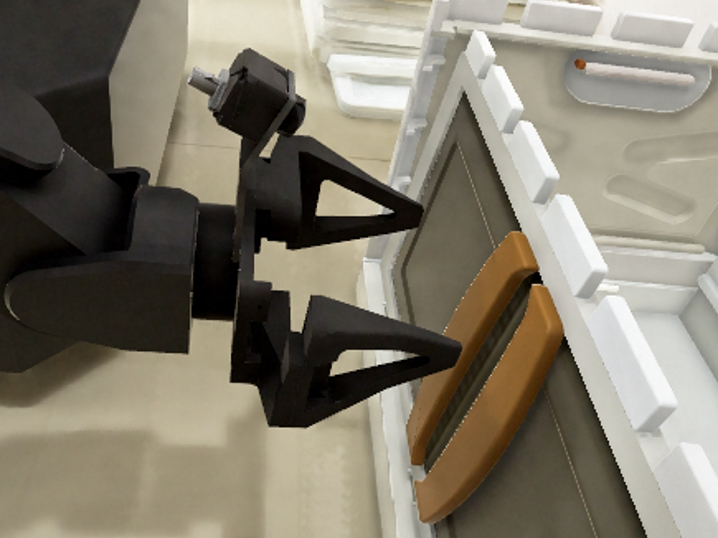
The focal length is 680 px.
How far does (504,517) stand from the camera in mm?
349

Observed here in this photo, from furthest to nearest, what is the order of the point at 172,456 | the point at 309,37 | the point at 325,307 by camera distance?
the point at 309,37 → the point at 172,456 → the point at 325,307

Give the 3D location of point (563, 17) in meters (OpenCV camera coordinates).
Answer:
(0.150, -0.185, 0.514)

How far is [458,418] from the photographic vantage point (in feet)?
1.378

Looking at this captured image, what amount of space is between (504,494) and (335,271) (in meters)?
0.364

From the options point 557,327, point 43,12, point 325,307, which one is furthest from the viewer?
point 43,12

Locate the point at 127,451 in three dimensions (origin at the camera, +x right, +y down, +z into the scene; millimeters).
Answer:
(-172, 136, 490)

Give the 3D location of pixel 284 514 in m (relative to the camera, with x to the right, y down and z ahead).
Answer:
(-0.053, 0.175, 0.480)

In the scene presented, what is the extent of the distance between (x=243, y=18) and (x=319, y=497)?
33.87 inches

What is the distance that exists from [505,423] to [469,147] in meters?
0.201

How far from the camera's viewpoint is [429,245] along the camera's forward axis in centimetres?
51.9

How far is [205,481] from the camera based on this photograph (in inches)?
19.12

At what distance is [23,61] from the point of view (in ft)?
1.261

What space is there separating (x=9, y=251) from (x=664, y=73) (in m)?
0.482

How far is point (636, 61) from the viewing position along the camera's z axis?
1.749ft

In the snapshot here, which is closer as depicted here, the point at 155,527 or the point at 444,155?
the point at 155,527

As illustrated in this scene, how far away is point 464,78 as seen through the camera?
0.490m

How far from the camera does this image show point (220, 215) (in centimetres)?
30.8

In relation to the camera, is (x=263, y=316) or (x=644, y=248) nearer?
(x=263, y=316)

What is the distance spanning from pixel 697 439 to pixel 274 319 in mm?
444

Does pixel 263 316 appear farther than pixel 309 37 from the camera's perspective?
No

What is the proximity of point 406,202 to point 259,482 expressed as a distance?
24.8cm

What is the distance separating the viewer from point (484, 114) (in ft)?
1.458
